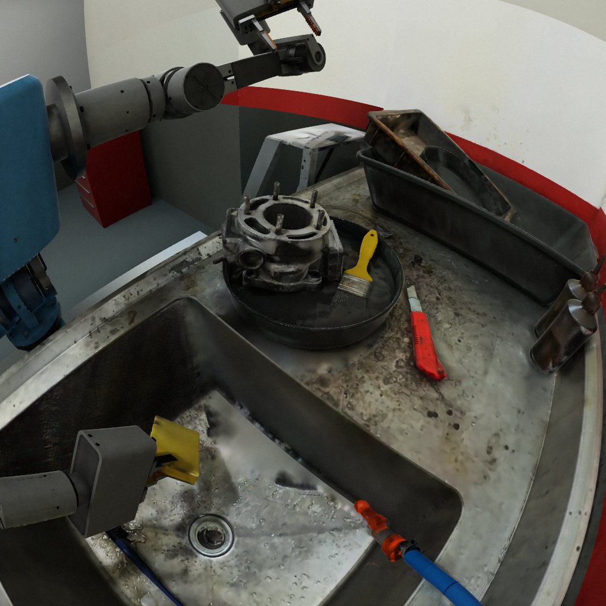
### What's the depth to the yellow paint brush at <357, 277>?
45.5 centimetres.

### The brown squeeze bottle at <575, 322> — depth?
30.9 centimetres.

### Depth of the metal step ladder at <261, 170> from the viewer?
84.2 centimetres.

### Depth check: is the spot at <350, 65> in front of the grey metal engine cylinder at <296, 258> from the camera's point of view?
No.

